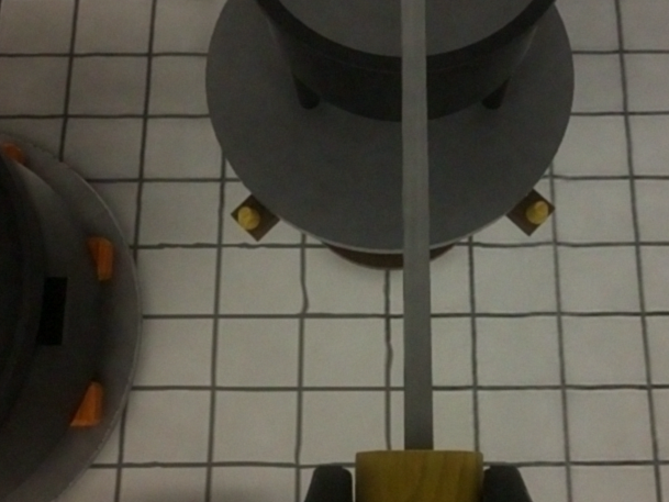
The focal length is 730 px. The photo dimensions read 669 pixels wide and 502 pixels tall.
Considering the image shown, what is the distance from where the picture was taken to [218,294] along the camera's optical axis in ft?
1.360

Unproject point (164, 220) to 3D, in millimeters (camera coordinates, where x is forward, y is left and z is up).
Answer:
(427, 97, 18)

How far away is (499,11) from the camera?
20.4 centimetres

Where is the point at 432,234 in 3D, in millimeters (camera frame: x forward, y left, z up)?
(279, -38, 6)

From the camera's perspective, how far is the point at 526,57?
11.53 inches

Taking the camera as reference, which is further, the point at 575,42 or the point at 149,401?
the point at 575,42

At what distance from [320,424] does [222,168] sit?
0.514 ft

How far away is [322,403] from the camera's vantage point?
397 mm

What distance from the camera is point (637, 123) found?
420 mm

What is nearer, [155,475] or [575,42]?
[155,475]

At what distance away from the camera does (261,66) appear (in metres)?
0.300

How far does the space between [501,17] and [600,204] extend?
0.235 meters

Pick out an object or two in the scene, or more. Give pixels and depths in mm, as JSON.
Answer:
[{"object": "brown stand", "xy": [541, 209], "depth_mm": 277}]

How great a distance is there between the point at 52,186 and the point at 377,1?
0.281 meters

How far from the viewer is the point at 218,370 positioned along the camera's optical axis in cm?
40.5

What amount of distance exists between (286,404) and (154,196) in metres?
0.142

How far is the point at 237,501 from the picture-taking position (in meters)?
0.390
